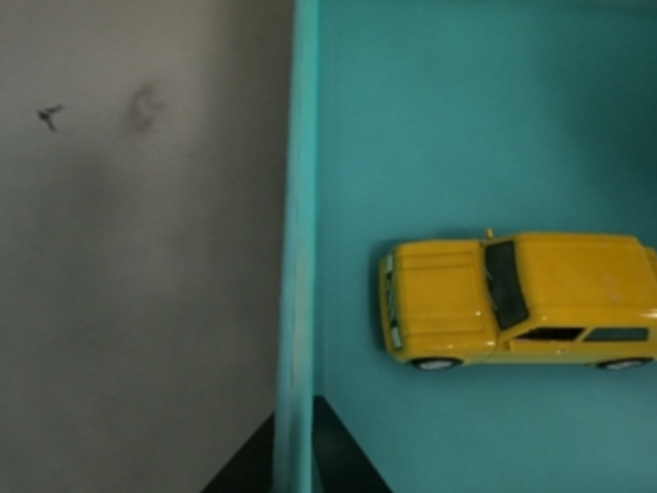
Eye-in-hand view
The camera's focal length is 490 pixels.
> Estimate the true distance between the yellow toy car at (474, 288) and point (345, 57).
5.5 inches
> Estimate the true distance between point (619, 98) and point (532, 303).
6.4 inches
> Estimate the true distance between point (631, 371) and point (363, 212).
4.7 inches
> Estimate the true distance between point (548, 67) and point (262, 401).
8.7 inches
> What is the depth value of the yellow toy car at (474, 288)?
6.5 inches
> Estimate the camera's range to point (631, 371).
7.3 inches
> closer to camera: point (345, 57) or point (363, 212)?
Point (363, 212)
